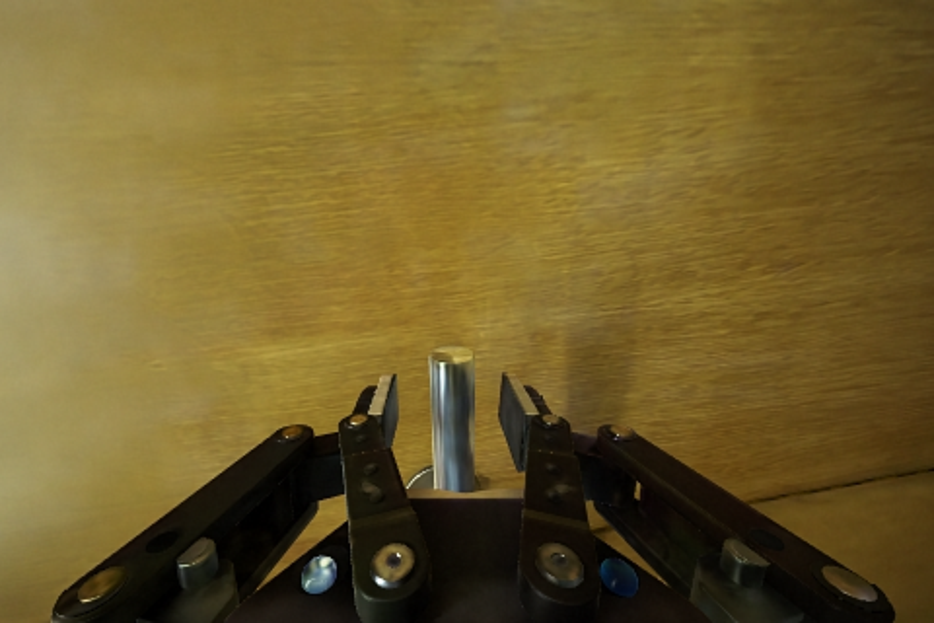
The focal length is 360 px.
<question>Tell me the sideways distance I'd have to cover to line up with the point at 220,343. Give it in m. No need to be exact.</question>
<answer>left 0.11 meters</answer>
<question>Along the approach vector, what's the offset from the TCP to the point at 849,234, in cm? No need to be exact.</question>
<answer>6 centimeters</answer>
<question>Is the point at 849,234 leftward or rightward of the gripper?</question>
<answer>right</answer>
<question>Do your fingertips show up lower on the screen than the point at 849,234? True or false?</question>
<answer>true</answer>
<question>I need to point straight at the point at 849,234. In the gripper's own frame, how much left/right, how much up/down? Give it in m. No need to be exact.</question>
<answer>right 0.23 meters, up 0.07 meters</answer>
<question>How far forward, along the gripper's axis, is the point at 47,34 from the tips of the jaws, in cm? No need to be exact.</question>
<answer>1 centimeter</answer>
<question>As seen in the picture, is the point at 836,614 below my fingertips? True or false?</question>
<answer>true</answer>
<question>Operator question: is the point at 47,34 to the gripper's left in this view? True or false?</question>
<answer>true</answer>
